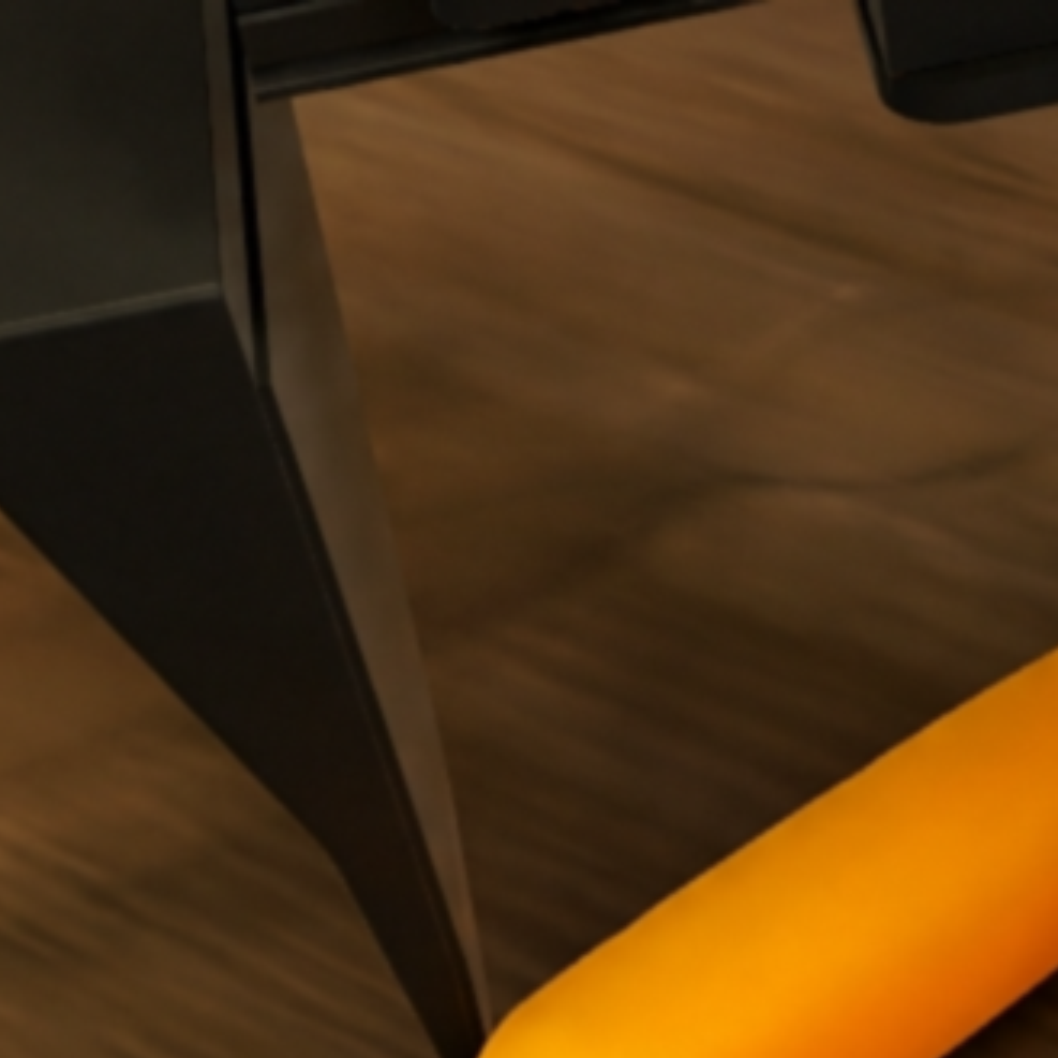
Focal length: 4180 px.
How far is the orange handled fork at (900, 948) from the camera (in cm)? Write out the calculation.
True span ≈ 2.1 cm
Endpoints: (806, 807), (962, 1041)
Apparent span = √((962 − 806)² + (1041 − 807)²) = 281 px
Depth = focal length × true span / apparent span = 4180 × 2.1 / 281 = 31.2 cm
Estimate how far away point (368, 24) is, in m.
0.258
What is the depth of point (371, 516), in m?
0.309
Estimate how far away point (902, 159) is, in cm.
40.4
